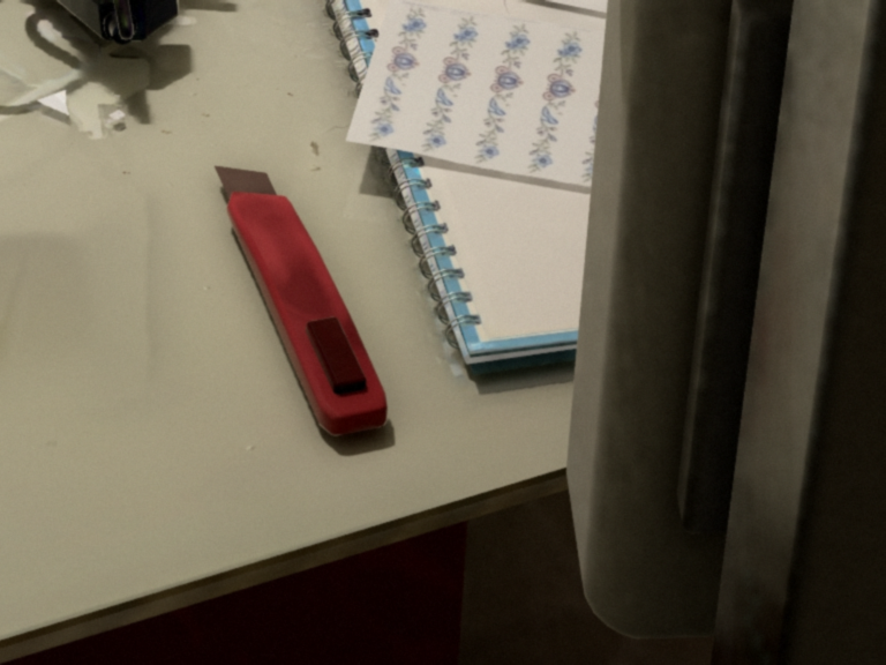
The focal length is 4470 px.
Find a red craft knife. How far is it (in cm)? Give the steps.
Location: (272, 240)
Opposite edges: (268, 309), (333, 281)
Size in the image = √((333 − 268)² + (309 − 281)²) = 71 px
Real size ≈ 2.6 cm
Distance = focal length × real size / size in the image = 4470 × 2.6 / 71 = 163.7 cm
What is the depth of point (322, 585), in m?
2.277
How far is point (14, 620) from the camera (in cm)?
154.4
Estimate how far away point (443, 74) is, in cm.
173.4
